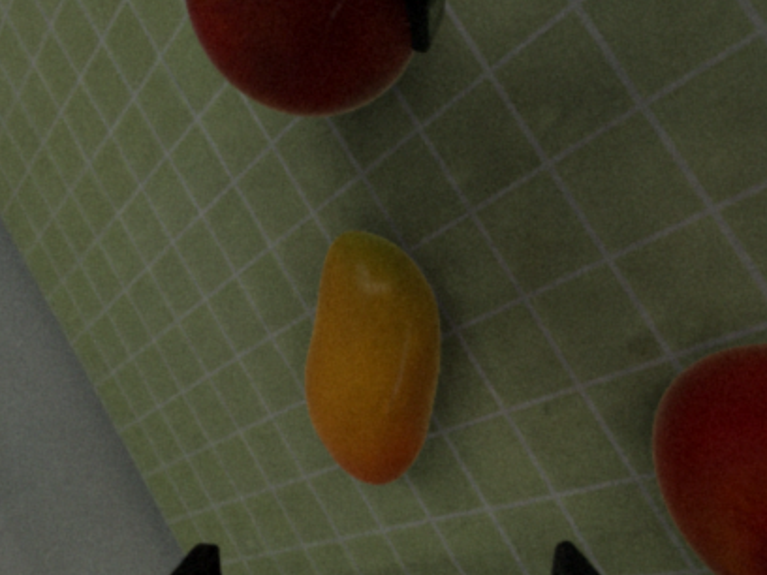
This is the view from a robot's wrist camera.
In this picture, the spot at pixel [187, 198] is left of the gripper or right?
left
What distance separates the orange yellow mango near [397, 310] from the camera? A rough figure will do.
7 in
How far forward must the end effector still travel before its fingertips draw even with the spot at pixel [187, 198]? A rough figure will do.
7 in
